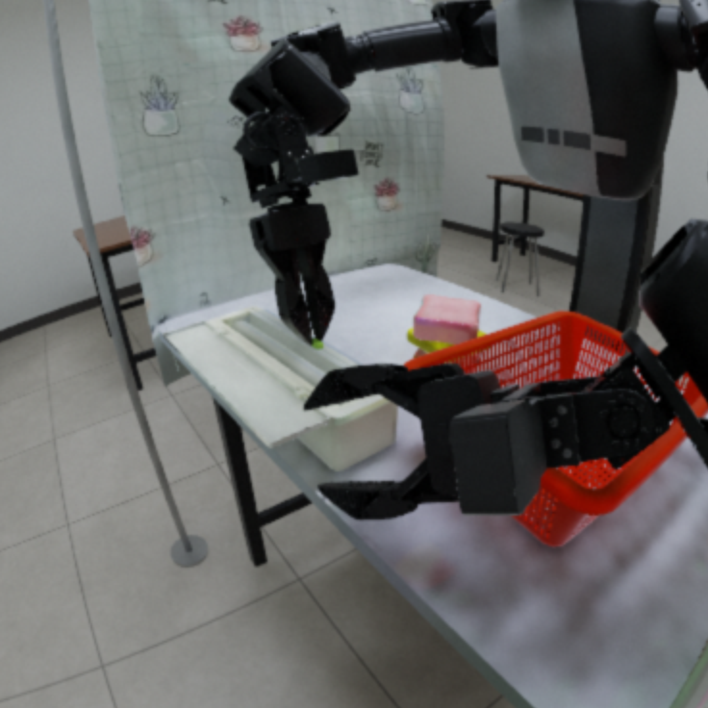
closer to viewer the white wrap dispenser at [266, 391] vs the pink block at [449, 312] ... white wrap dispenser
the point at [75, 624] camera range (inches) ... 36.4
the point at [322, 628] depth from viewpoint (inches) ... 39.5
